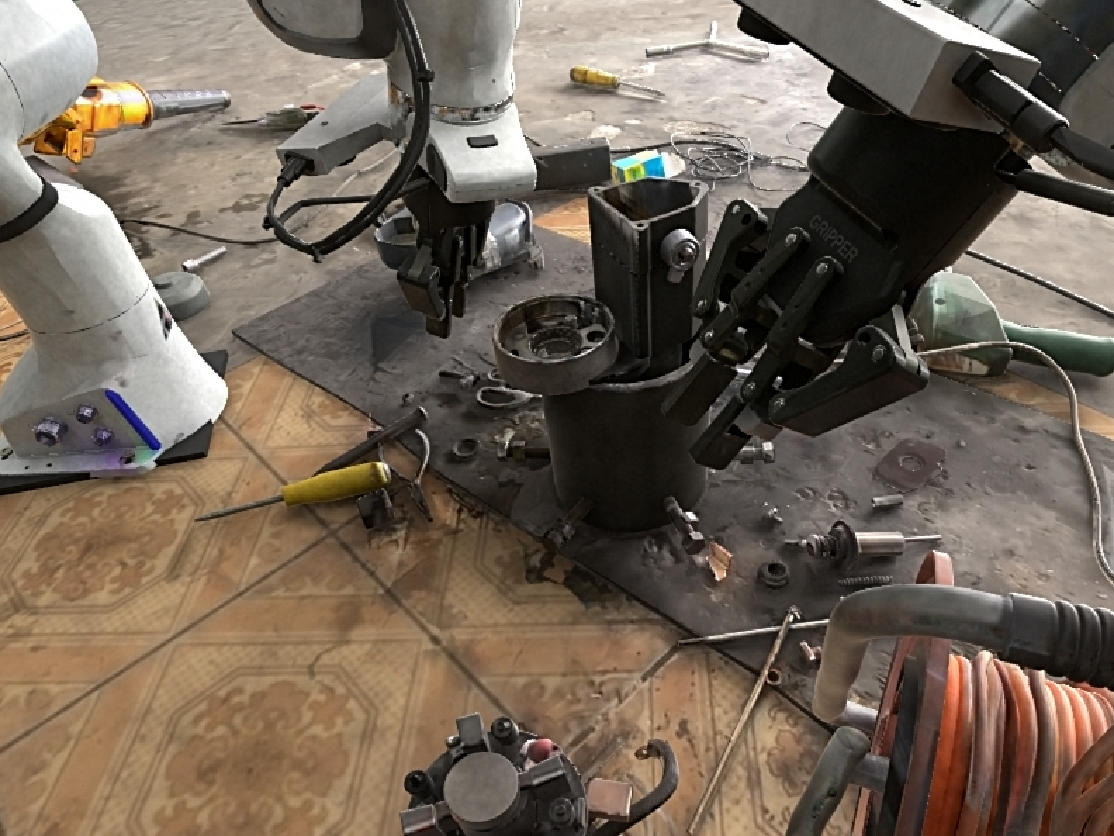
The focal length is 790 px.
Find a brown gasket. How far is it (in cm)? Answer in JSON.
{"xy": [893, 473], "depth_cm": 69.0}
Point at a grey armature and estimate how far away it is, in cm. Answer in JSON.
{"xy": [487, 783], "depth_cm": 31.4}
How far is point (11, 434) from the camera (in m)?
0.757
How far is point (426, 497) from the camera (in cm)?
72.0
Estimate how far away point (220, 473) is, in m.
0.761
